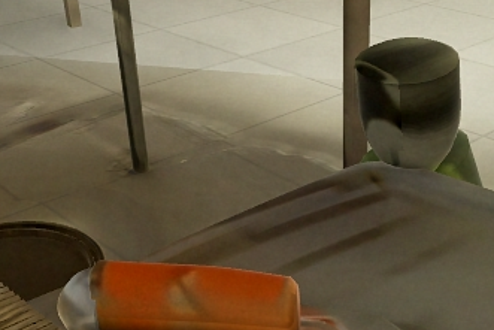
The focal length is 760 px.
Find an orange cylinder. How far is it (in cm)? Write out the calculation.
Location: (215, 300)
Edges: (91, 296), (299, 307)
Size in the image = sqrt((299 - 91)^2 + (307 - 296)^2) = 208 px
True size ≈ 11.4 cm
Depth = focal length * true size / size in the image = 760 * 11.4 / 208 = 41.7 cm
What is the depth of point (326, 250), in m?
0.55
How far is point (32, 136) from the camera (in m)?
1.26
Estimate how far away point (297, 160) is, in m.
1.18
